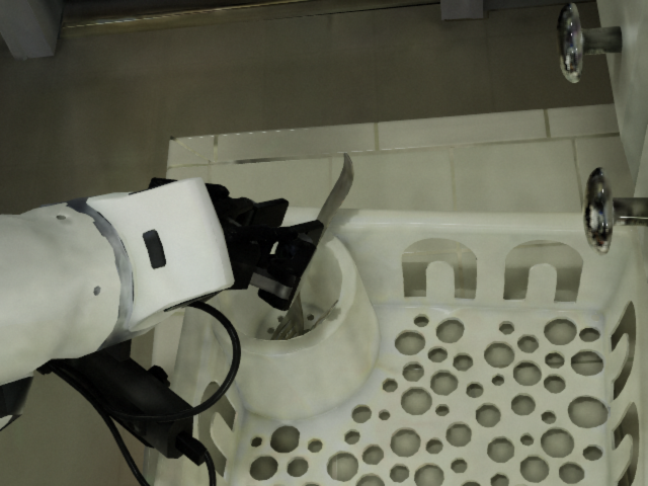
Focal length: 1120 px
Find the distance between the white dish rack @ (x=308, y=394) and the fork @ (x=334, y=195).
About 6.1 inches.

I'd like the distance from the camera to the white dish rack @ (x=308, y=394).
About 33.5 inches.

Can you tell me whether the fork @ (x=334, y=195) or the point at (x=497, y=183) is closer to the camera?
The fork @ (x=334, y=195).

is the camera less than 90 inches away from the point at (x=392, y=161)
Yes.

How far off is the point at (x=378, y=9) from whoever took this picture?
About 92.5 inches.

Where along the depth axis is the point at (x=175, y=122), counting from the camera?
About 88.9 inches.

